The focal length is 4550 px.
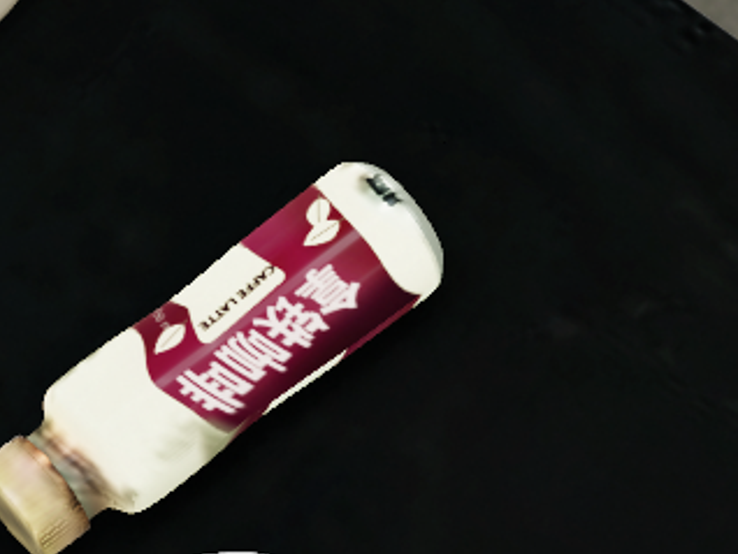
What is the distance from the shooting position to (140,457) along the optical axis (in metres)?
1.53

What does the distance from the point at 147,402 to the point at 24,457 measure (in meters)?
0.05

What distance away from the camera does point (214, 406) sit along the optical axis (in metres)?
1.54

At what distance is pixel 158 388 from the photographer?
1535 mm

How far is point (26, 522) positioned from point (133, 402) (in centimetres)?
5.4

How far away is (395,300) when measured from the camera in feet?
5.14

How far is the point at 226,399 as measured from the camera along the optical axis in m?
1.54

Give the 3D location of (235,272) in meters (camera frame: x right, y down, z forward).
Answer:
(-0.046, -0.002, 1.556)

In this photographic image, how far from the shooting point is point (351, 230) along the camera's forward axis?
1558mm

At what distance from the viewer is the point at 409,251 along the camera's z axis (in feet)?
5.13

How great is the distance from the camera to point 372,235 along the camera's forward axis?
1558 millimetres

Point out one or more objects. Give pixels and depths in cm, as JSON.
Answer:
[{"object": "latte bottle", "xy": [342, 256], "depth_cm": 155.5}]

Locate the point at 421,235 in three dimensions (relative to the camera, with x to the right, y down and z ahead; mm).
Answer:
(18, -14, 1564)
